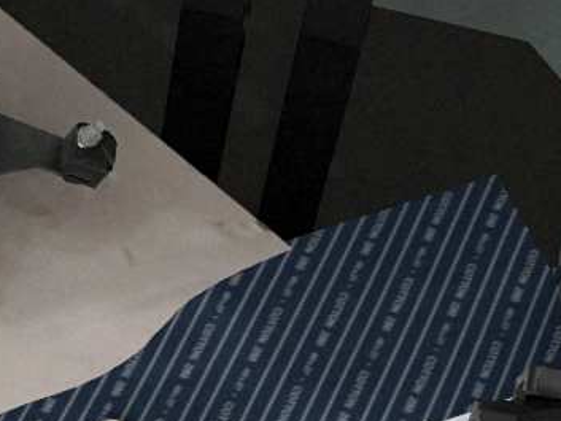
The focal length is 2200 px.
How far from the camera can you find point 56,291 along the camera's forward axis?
1.386m

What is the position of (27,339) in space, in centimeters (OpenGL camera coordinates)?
(-15.7, -8.0, -136.4)

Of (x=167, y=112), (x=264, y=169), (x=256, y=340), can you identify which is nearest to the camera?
(x=256, y=340)

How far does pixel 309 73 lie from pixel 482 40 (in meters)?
0.477

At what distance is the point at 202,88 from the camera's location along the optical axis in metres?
1.790

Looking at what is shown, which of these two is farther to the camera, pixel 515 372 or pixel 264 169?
pixel 264 169

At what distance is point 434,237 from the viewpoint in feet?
4.738

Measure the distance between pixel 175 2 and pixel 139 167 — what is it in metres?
0.738

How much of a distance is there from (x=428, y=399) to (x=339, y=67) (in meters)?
0.434

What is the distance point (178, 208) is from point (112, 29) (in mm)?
730

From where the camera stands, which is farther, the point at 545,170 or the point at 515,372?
the point at 545,170

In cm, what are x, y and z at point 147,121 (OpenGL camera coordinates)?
(-12.6, 8.4, -208.0)

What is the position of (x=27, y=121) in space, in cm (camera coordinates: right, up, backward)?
(-16.7, 5.9, -145.5)

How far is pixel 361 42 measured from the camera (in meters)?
1.718

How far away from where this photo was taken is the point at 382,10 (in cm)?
219.2

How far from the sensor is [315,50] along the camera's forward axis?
5.652 feet

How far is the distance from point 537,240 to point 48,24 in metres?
0.513

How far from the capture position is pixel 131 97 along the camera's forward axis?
2.093m

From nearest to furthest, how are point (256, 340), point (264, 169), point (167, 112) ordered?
point (256, 340) → point (167, 112) → point (264, 169)

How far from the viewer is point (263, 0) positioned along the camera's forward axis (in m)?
2.179

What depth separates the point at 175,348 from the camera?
4.504ft

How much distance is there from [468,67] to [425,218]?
2.406ft

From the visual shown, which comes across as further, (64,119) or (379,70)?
(379,70)
